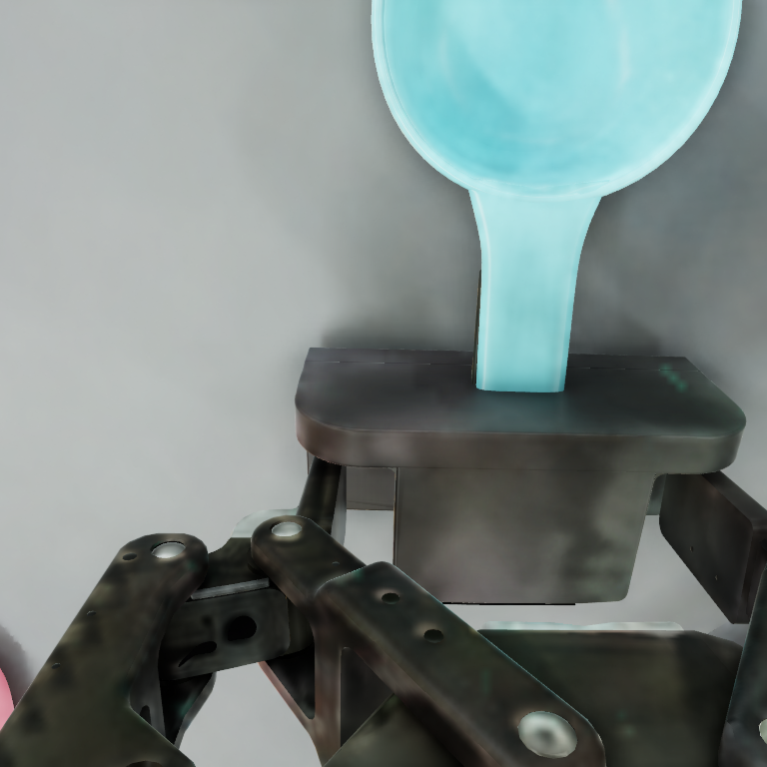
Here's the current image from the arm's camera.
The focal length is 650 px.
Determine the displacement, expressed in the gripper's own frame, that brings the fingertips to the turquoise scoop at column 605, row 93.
0.023 meters to the right, 0.090 meters up, 0.012 meters forward
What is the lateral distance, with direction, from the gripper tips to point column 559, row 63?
0.012 meters to the right
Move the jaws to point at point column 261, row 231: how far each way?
0.061 meters to the left, 0.059 meters up
